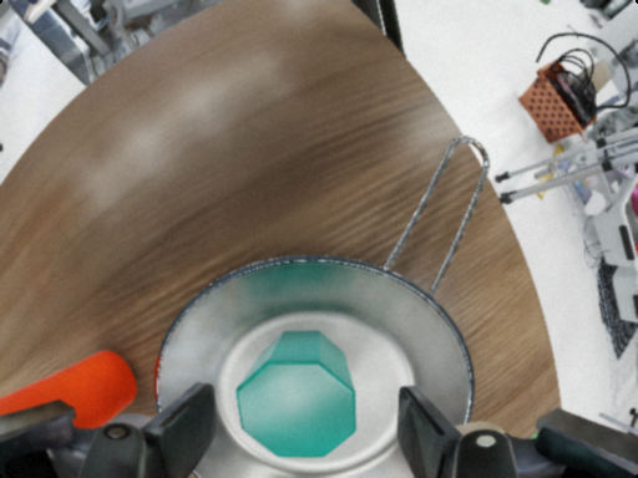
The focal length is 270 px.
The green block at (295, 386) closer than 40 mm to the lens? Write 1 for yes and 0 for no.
0
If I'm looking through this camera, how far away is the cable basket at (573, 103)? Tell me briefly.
Somewhere near 621 mm.
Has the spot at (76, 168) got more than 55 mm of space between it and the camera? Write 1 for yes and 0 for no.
1
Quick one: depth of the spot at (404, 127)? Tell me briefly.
125 mm or so.
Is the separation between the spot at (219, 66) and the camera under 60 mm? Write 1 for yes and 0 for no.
0
